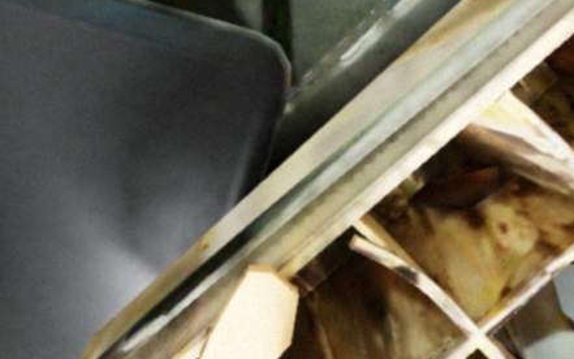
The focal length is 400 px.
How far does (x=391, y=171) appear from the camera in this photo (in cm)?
16.1

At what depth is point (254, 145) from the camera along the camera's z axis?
36.7 centimetres

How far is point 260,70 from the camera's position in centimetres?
34.6

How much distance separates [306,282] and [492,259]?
122 millimetres

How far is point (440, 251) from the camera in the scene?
0.23m

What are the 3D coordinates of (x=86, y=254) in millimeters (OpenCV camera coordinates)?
(-196, 68, 367)

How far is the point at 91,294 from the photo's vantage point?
378 mm

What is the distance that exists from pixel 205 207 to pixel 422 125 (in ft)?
0.81

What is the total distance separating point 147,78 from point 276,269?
23.9cm

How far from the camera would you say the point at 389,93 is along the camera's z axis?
227mm

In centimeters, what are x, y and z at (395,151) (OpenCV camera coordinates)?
(3.9, -1.3, 16.8)

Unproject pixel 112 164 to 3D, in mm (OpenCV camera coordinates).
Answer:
(-165, -16, 347)

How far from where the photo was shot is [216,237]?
257mm

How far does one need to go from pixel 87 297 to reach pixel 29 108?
18.8cm

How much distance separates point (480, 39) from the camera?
0.548ft

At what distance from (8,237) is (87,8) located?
0.23 metres

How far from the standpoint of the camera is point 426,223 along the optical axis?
10.26 inches
